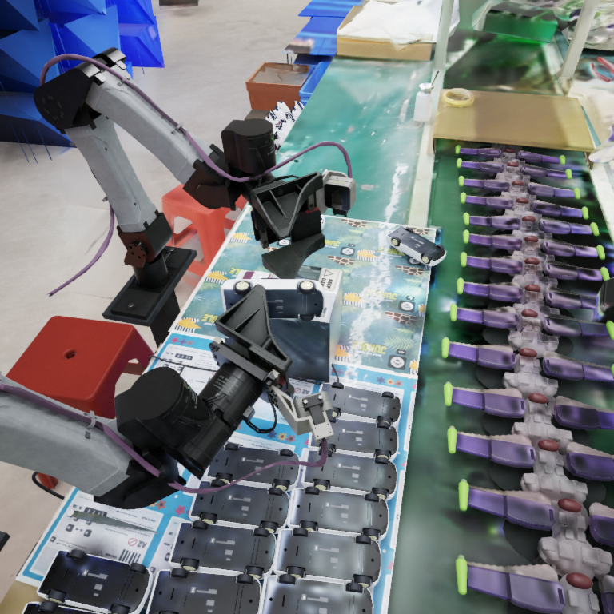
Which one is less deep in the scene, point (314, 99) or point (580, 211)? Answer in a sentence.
Between point (314, 99) and point (580, 211), the one closer to the camera is point (580, 211).
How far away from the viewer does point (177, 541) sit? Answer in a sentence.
Point (177, 541) lies at roughly 60.0 cm from the camera.
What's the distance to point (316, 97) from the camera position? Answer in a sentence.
The range from the camera to point (316, 97) is 167.3 cm.
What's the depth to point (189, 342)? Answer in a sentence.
In this image, the depth of point (189, 342) is roughly 88.0 cm.
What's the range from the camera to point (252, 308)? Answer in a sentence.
Point (252, 308) has a depth from the camera of 57.2 cm.
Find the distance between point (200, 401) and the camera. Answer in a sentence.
The range from the camera to point (200, 401) is 48.8 cm.
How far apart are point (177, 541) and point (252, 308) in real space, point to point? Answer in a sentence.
The Euclidean distance from point (177, 541) to point (252, 308) measures 30.7 cm.
